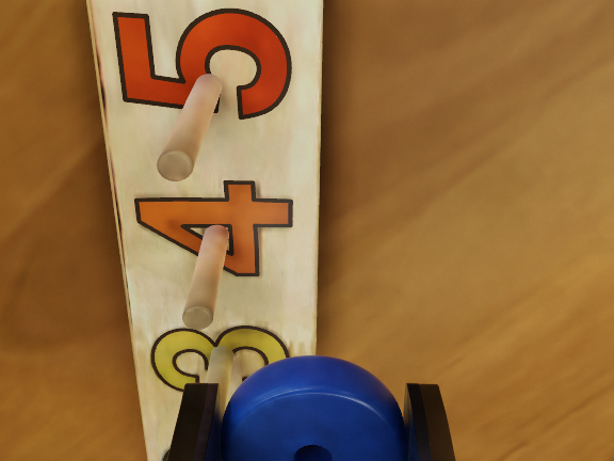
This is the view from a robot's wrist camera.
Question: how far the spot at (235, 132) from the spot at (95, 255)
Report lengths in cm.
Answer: ~6.3 cm.

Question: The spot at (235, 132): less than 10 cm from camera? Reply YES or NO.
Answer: NO.

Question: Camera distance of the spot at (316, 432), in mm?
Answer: ~143 mm.

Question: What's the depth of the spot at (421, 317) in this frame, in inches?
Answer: ~8.7 in.

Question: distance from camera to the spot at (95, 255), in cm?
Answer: ~21.2 cm.

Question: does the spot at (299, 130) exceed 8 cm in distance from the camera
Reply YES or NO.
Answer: YES.

